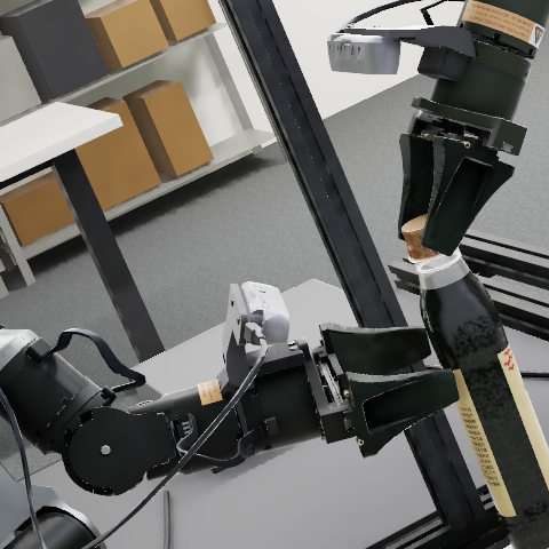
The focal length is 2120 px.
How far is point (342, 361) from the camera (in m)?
1.489
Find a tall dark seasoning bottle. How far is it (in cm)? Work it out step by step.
Location: (446, 292)
Endpoints: (458, 410), (524, 385)
Apparent size = √((524 − 458)² + (410 − 385)²) = 71 px
True size ≈ 4.8 cm
Depth = focal length × true size ÷ apparent size = 2120 × 4.8 ÷ 71 = 143.3 cm
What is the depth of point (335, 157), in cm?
162.4
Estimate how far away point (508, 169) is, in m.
1.387
